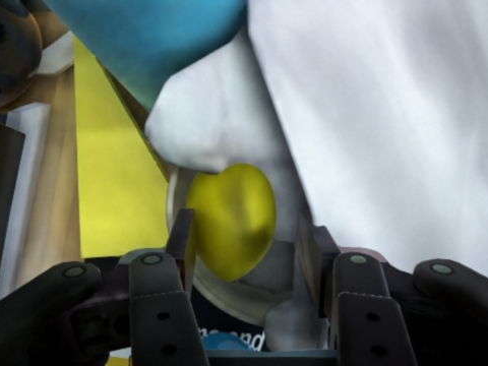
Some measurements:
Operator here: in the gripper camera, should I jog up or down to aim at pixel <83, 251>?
Down, in the camera frame.
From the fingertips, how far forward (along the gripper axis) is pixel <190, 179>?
3.3 cm or so.
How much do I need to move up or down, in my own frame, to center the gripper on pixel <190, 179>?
About 1.1 cm up.
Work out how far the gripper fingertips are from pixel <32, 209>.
roughly 18.7 cm
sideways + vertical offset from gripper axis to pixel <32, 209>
The in-plane displacement from the gripper axis to pixel <32, 209> amounts to 14.3 cm to the left and 3.6 cm down.
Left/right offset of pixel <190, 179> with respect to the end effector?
2.4 cm to the left to line up with pixel <190, 179>.
